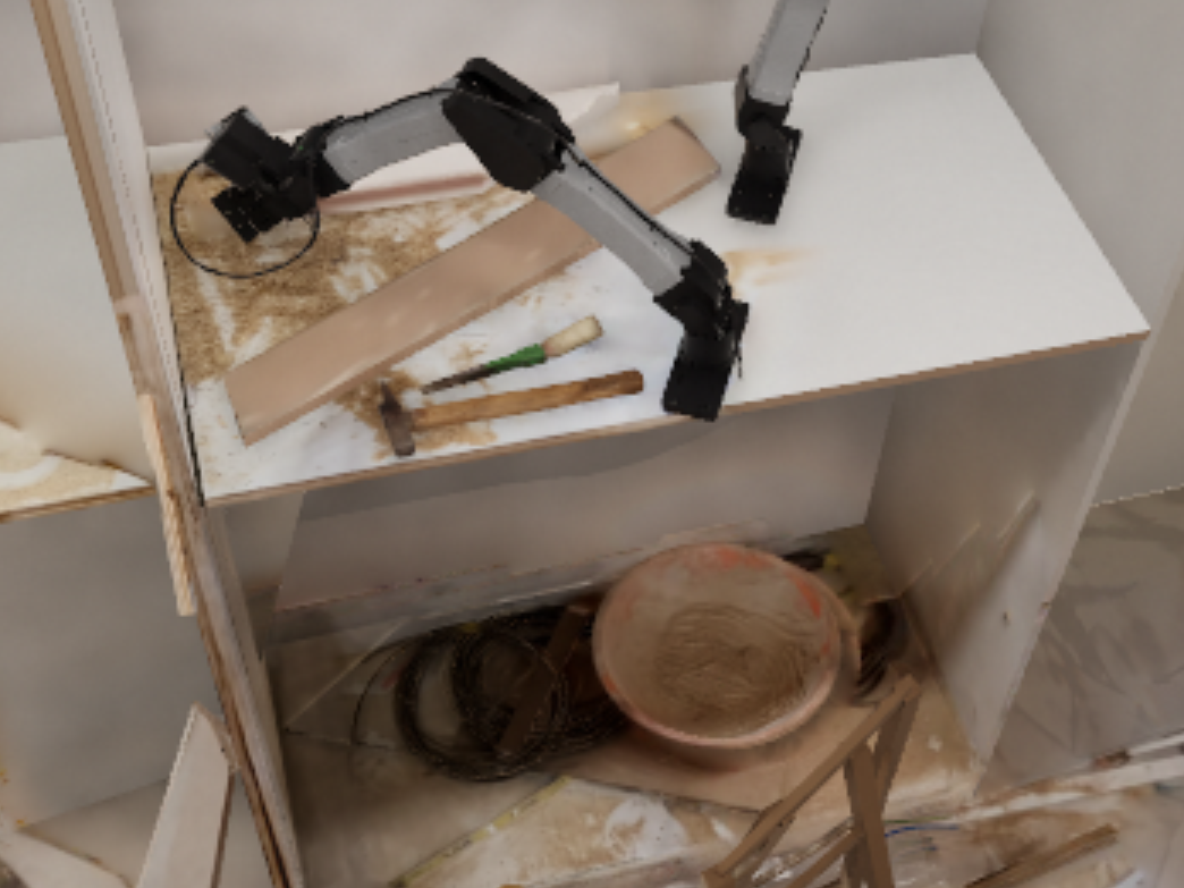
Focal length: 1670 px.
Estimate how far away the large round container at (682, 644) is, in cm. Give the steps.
Physical size ≈ 44.6 cm
Opposite edges: (592, 644), (840, 644)
Size in the image = 840 - 592 = 248 px
Depth = focal length · physical size / size in the image = 1670 · 44.6 / 248 = 300.3 cm
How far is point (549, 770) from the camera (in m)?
2.947
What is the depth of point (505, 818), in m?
2.892
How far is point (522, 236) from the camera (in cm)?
212.9
